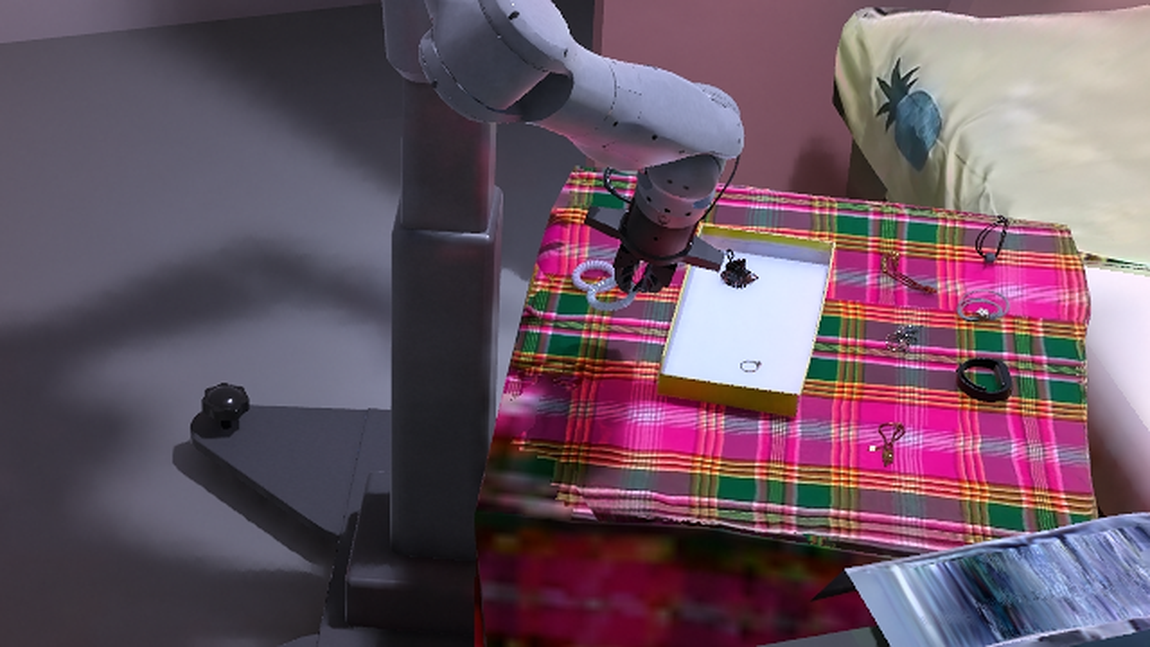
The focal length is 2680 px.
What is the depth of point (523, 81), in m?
2.388
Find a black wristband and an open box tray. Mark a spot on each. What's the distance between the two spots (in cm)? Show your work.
Black wristband: pixel (1003, 387), depth ≈ 287.6 cm
Open box tray: pixel (766, 324), depth ≈ 296.6 cm
Gap in the image plane ≈ 25.7 cm
Depth gap = 296.6 − 287.6 = 9.0 cm
Total distance = √(gap in the image plane² + depth gap²) = √(25.7² + 9.0²) = 27.2 cm
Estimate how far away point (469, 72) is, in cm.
237.6
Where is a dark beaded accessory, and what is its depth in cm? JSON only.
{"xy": [739, 270], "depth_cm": 301.2}
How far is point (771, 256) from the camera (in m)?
3.068
